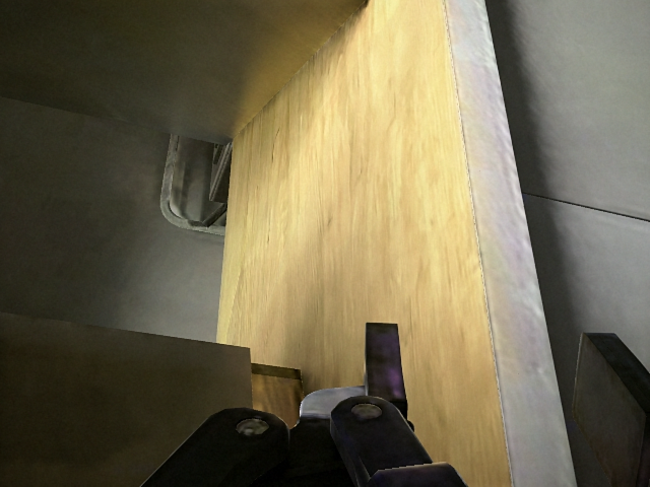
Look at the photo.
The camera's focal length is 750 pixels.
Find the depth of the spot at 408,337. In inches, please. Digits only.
15.5
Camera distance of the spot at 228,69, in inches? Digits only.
32.3
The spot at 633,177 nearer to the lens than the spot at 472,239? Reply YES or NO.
NO
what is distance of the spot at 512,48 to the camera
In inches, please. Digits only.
18.4
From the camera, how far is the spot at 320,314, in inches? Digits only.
21.8
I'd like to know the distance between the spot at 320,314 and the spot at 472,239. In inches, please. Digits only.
9.0
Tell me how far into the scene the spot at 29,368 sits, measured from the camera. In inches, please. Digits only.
18.7
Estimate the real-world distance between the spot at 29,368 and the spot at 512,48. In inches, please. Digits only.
14.3
